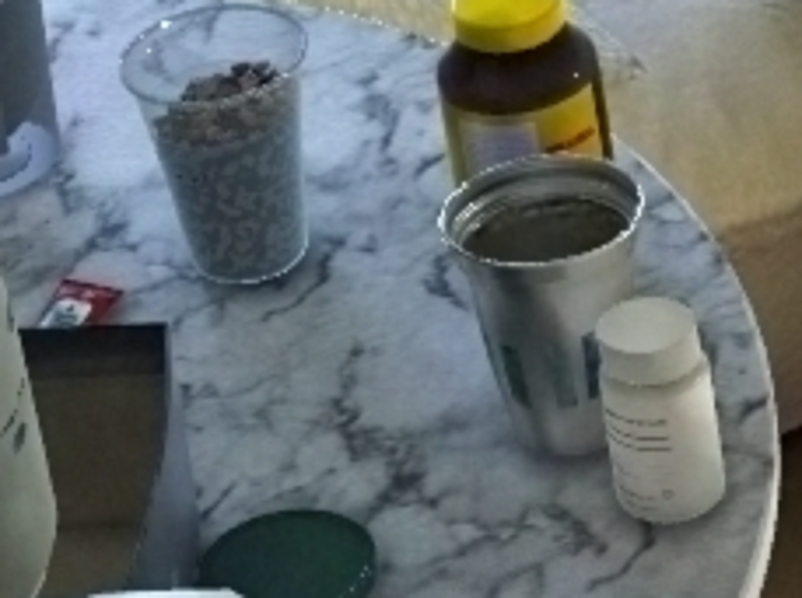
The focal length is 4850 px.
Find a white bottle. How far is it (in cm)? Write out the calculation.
Position in the image: (681, 484)
Edges: (609, 447), (717, 431)
Size in the image = √((717 − 609)² + (447 − 431)²) = 109 px
Physical size ≈ 5.0 cm
Depth = focal length × physical size ÷ size in the image = 4850 × 5.0 ÷ 109 = 222.5 cm
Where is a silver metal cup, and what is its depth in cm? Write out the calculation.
Position in the image: (548, 243)
Edges: (514, 429), (549, 154)
Size in the image = √((549 − 514)² + (429 − 154)²) = 277 px
Physical size ≈ 13.4 cm
Depth = focal length × physical size ÷ size in the image = 4850 × 13.4 ÷ 277 = 234.6 cm
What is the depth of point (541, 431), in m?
2.327
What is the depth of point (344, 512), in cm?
232.7
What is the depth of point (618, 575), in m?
2.246
